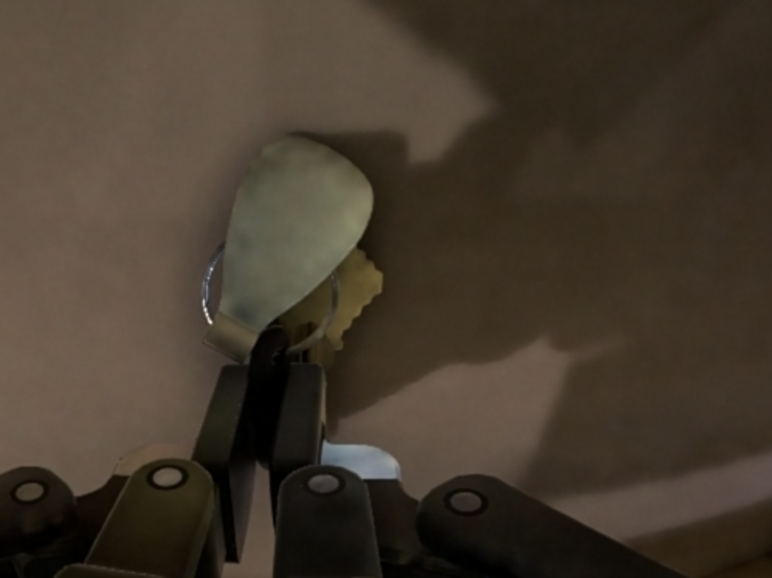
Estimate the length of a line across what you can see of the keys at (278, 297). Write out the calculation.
Real size: about 3.1 cm
Edge pixels: (212, 255), (340, 336)
Size in pixels = sqrt((340 - 212)^2 + (336 - 255)^2) = 151 px
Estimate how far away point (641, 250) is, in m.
0.118
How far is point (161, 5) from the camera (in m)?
0.105
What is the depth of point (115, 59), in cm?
10.8
